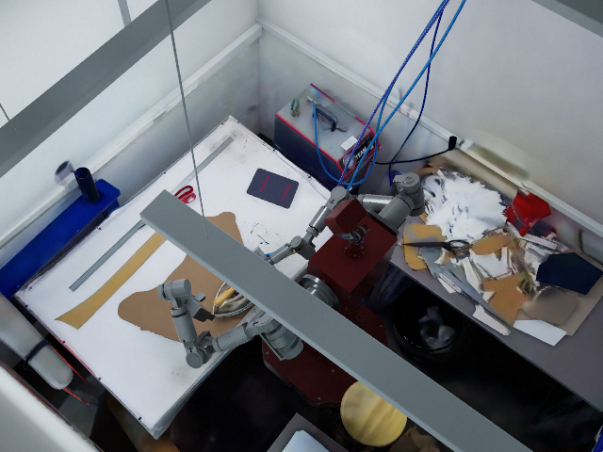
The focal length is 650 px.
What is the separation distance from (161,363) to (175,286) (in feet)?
1.793

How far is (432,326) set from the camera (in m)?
3.258

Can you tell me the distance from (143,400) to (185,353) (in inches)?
8.97

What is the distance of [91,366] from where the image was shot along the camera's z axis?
247.2 cm

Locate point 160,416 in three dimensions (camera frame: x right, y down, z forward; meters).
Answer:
(-0.518, 0.702, 2.399)

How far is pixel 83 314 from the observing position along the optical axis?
2565 mm

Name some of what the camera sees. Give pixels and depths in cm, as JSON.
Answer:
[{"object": "orange-brown card", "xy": [506, 292], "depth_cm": 279.4}, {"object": "black shears", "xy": [448, 246], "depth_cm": 286.8}, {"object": "dark blue cloth", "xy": [577, 270], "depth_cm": 282.1}]

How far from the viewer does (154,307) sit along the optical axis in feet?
8.494

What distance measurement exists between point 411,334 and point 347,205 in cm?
148.7

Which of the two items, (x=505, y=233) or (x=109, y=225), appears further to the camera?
(x=505, y=233)

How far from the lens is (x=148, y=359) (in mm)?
2496

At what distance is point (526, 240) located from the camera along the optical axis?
292.8 cm

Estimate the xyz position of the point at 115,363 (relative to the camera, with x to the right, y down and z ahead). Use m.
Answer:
(-0.708, 0.525, 2.482)

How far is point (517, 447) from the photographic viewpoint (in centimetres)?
125.1

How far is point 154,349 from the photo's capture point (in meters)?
2.515

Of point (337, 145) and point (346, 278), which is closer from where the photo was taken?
point (346, 278)

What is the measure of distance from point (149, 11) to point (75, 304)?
4.335 feet

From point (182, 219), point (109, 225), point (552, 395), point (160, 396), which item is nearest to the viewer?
point (182, 219)
